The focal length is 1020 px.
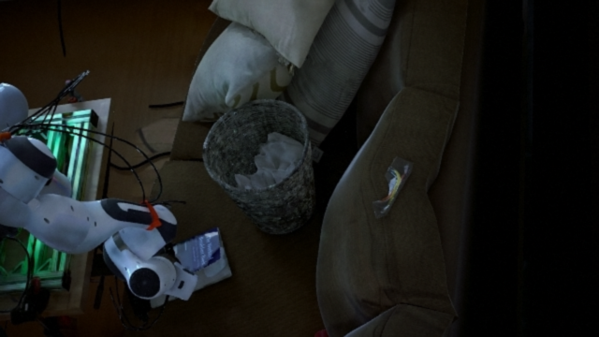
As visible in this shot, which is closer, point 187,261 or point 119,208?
point 119,208

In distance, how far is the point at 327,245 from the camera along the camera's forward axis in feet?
7.82

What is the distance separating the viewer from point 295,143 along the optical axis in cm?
263.0

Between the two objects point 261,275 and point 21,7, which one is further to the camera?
point 21,7

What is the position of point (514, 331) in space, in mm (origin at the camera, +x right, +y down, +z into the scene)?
(601, 457, 2848)

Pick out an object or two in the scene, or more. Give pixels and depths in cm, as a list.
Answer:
- grey wicker basket [276,201]: 251.0 cm
- couch [415,119]: 224.4 cm

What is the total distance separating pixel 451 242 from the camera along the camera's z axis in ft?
7.25

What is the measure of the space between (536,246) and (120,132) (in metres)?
1.53

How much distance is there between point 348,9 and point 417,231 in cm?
63.2

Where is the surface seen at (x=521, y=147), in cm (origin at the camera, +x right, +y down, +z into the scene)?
(63.9, -6.1, 292.7)

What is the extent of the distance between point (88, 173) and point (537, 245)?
50.99 inches

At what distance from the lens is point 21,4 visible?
4.11 metres

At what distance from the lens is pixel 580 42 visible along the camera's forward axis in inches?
128.12

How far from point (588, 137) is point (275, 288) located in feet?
3.68

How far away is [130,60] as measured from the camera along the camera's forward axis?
12.413ft

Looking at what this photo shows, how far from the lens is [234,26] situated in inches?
109.30

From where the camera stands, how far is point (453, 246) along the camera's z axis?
2211 mm

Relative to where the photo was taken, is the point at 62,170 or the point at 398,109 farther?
the point at 62,170
